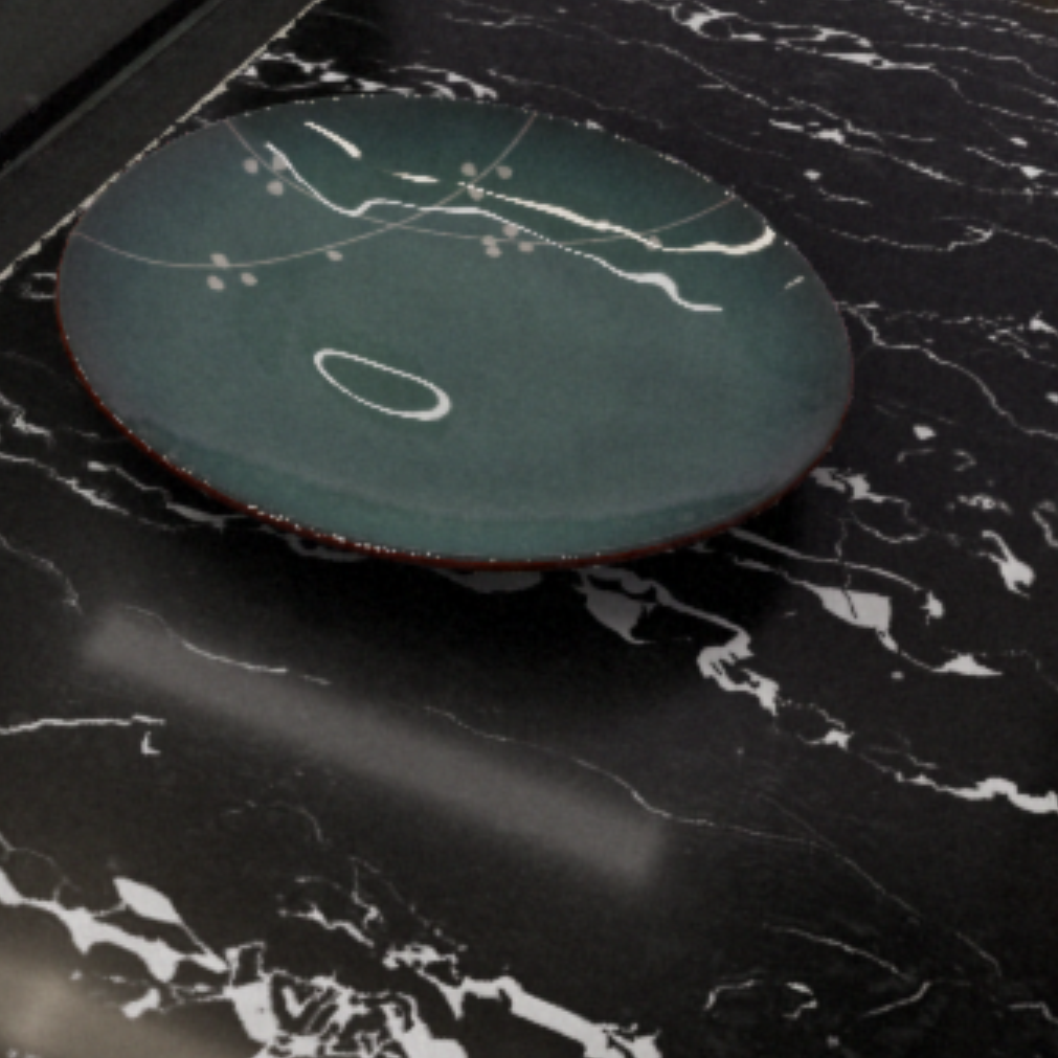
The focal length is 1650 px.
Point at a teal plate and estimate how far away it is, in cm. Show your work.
Position in the image: (475, 419)
Edges: (59, 332), (847, 332)
Size in the image = 847 - 59 = 788 px
Actual size ~ 21.1 cm
Distance = focal length * actual size / size in the image = 1650 * 21.1 / 788 = 44.2 cm
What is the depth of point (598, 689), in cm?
38.4
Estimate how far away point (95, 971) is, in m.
0.319
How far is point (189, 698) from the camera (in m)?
0.370
